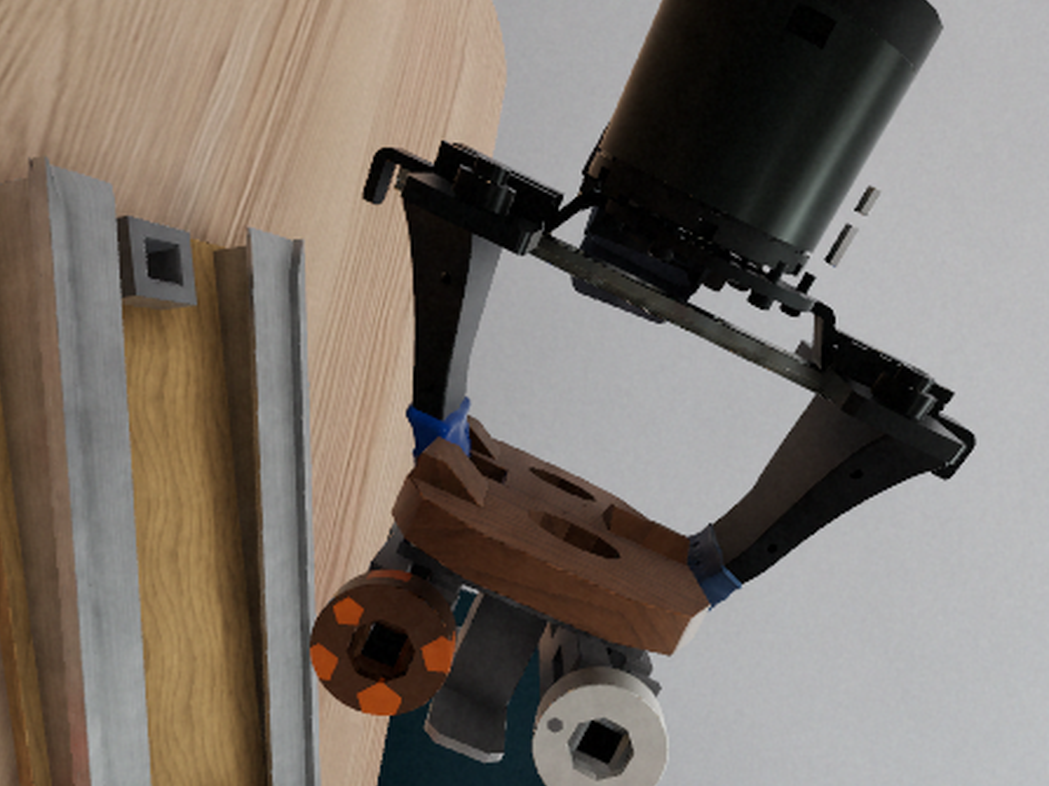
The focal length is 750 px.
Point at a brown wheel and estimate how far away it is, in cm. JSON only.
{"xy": [360, 637], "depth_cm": 17.4}
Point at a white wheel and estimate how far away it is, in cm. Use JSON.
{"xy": [613, 737], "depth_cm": 18.4}
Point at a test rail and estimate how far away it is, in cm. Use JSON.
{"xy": [179, 735], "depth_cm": 30.4}
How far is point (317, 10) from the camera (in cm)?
40.8
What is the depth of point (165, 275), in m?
0.288
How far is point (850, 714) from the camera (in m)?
1.197
